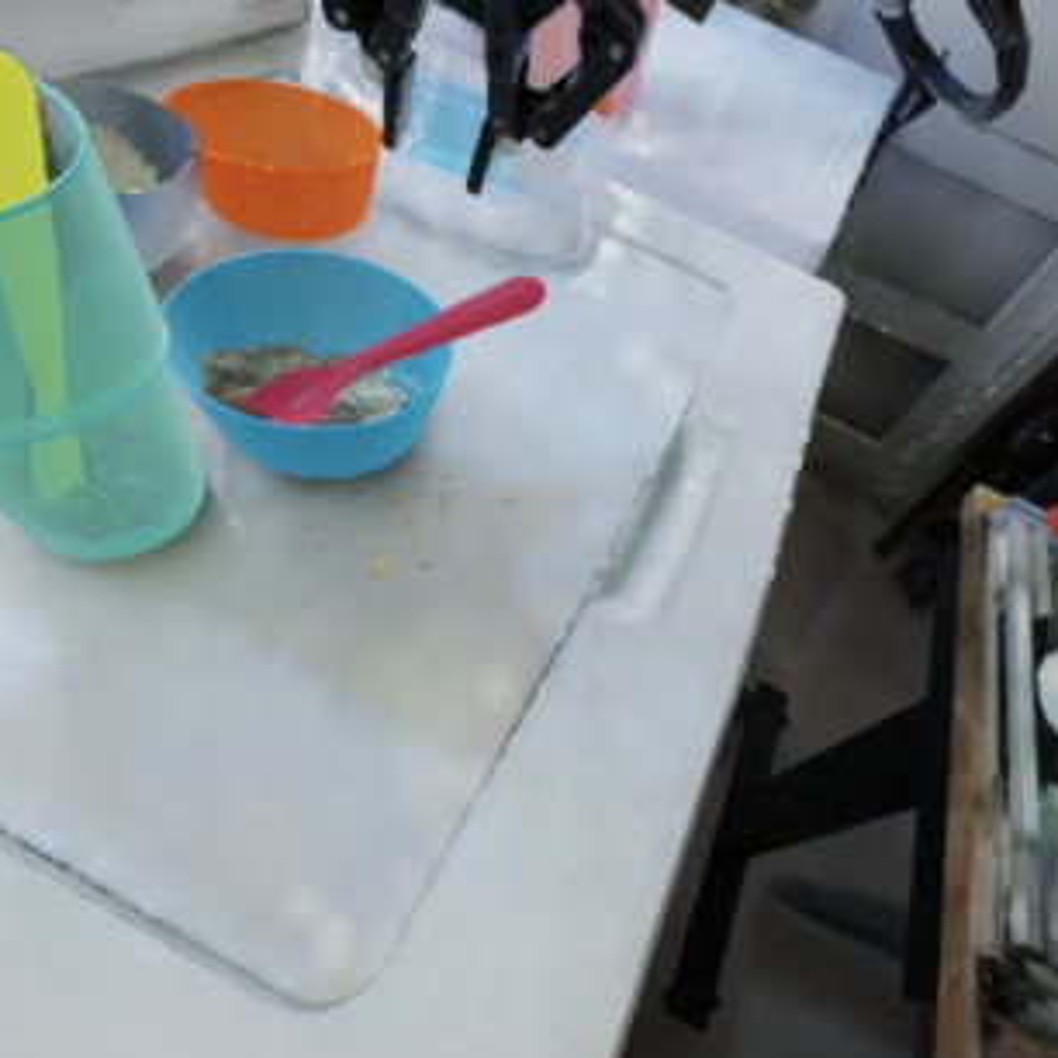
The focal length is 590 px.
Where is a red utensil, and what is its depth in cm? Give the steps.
Position in the image: (475, 312)
Opposite edges: (263, 414), (539, 276)
Apparent span = sqrt((539 - 263)^2 + (414 - 276)^2) = 309 px
Actual span: about 14.5 cm
Depth = focal length * actual span / apparent span = 590 * 14.5 / 309 = 27.7 cm
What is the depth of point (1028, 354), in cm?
132.9
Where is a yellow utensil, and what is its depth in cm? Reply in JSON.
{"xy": [8, 153], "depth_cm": 12.7}
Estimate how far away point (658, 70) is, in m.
0.745
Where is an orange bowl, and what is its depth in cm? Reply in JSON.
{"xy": [254, 129], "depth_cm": 39.1}
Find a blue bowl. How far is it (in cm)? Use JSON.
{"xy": [278, 312], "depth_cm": 30.2}
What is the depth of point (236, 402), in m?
0.273
